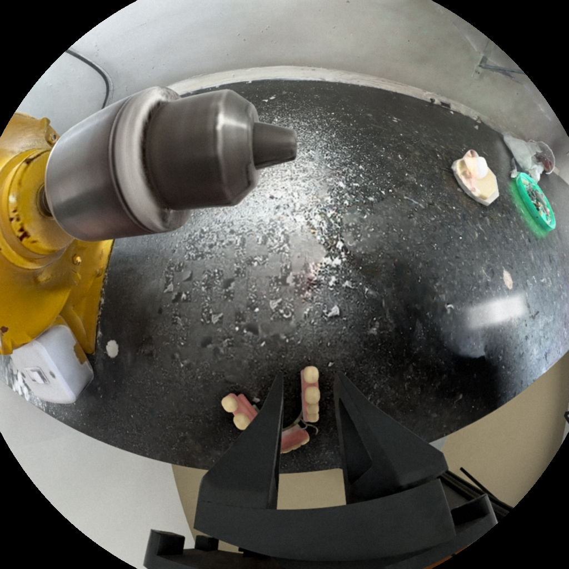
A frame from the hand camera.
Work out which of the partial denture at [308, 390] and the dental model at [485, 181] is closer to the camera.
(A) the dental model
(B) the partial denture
B
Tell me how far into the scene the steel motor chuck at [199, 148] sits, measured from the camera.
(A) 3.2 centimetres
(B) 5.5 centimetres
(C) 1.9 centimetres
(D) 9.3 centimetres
A
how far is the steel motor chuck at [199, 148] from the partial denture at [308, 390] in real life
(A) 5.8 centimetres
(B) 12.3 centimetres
B
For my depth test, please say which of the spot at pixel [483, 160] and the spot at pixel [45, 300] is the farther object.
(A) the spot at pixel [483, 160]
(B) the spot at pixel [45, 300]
A
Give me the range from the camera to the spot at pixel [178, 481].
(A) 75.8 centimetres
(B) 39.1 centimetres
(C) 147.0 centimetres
A
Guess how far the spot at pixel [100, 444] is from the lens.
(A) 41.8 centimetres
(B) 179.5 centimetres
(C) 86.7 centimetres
A
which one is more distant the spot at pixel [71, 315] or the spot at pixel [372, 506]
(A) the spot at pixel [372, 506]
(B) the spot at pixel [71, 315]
B
